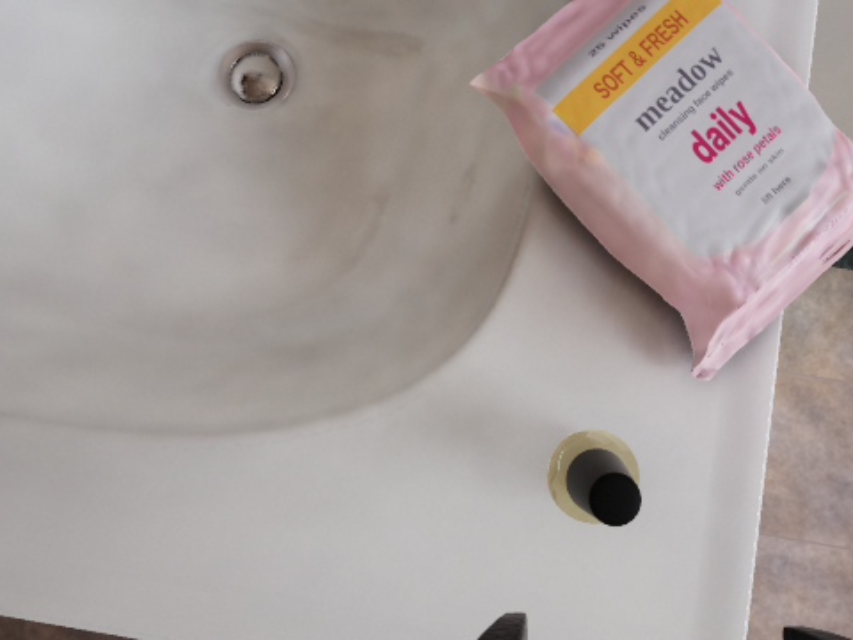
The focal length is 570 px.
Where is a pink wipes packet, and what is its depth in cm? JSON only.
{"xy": [676, 189], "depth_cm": 20.3}
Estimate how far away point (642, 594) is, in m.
0.227
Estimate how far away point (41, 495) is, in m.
0.231
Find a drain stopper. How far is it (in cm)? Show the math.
Position in the image: (262, 73)
Endpoints: (229, 78), (282, 78)
Size in pixels = 282 − 229 = 53 px
Real size ≈ 3.6 cm
Depth = focal length × real size ÷ size in pixels = 570 × 3.6 ÷ 53 = 38.7 cm
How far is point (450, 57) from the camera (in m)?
0.351
